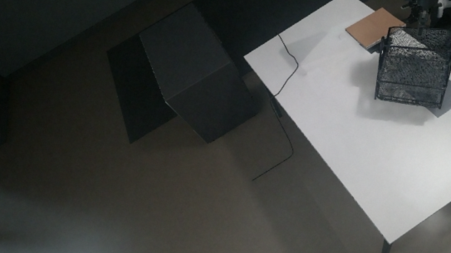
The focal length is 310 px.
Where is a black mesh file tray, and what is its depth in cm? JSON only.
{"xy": [445, 80], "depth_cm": 123.2}
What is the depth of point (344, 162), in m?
1.379
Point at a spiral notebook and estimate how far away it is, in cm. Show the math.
Location: (366, 35)
Edges: (355, 39), (394, 16)
Size in the image = sqrt((394 - 355)^2 + (39 - 16)^2) = 45 px
Physical size ≈ 25.6 cm
Distance = focal length * physical size / size in the image = 310 * 25.6 / 45 = 176.4 cm
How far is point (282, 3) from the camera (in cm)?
320.4
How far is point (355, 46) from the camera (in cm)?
170.4
